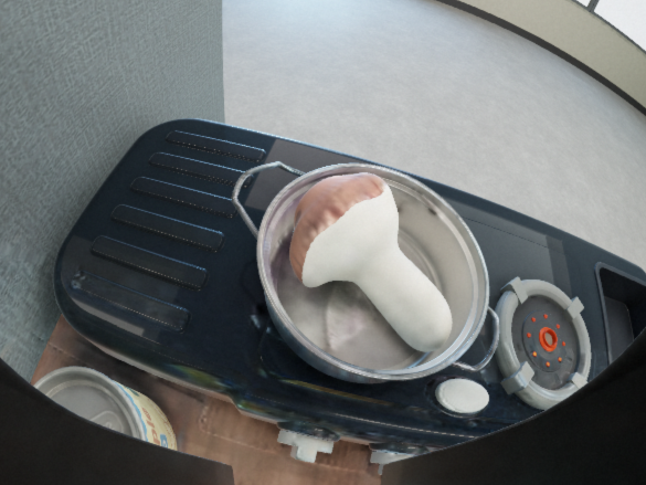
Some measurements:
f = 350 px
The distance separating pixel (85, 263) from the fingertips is 15.6 cm.
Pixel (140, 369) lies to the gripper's left.
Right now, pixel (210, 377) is 8.4 cm from the gripper tips.
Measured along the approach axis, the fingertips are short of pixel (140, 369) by 10.5 cm.
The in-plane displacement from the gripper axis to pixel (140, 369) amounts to 9.6 cm left and 2.0 cm down.
